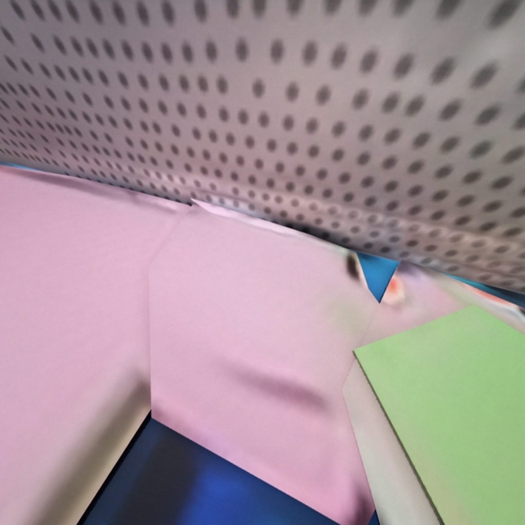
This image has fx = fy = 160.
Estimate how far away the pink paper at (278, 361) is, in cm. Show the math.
True size ≈ 8.2 cm
Edge pixels: (150, 359), (353, 363)
Size in the image = √((353 − 150)² + (363 − 359)²) = 203 px
Depth = focal length × true size ÷ size in the image = 160 × 8.2 ÷ 203 = 6.5 cm
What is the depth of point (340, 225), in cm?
10.4
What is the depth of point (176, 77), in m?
0.078
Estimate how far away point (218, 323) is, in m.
0.074
